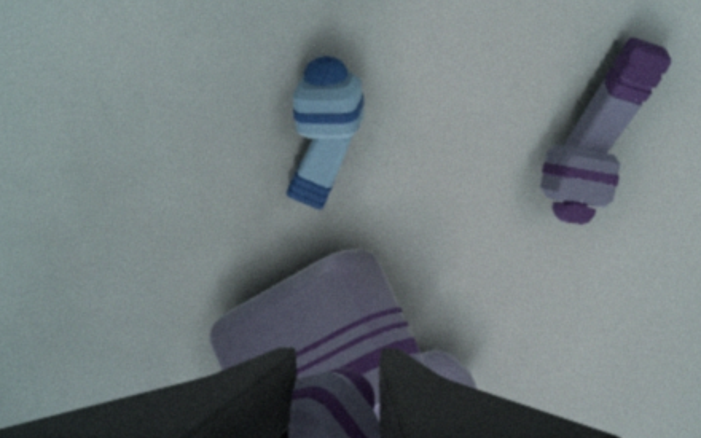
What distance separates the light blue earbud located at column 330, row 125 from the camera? 0.250 m
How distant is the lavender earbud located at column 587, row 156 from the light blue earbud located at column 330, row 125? 0.053 m
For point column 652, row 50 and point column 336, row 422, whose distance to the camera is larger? point column 652, row 50
